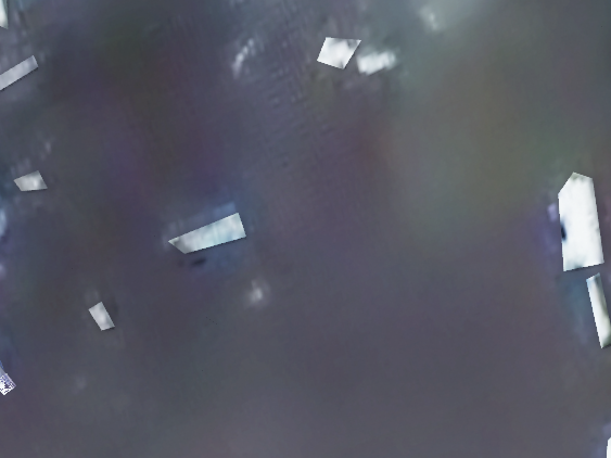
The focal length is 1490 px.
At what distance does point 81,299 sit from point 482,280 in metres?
0.335

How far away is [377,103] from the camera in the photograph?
131.9cm

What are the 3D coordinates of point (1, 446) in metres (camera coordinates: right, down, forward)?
(-0.239, 0.171, 1.172)

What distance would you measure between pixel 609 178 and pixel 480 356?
198 mm

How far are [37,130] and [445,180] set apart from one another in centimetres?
39.2

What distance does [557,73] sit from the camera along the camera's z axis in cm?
130.0

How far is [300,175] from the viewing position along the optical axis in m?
1.285

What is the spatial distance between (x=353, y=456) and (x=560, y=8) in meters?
0.484

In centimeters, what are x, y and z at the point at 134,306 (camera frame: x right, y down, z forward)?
(-14.2, 6.4, 123.2)

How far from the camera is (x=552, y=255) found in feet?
3.877

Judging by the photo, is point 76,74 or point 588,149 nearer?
point 588,149

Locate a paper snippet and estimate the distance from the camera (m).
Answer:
(585, 229), 1.188 m

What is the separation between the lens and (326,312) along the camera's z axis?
1191 mm

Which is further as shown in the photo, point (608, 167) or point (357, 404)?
point (608, 167)

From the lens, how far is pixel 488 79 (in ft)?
4.300

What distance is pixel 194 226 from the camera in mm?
1273

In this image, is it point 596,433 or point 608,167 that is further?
point 608,167

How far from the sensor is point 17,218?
131.7 cm
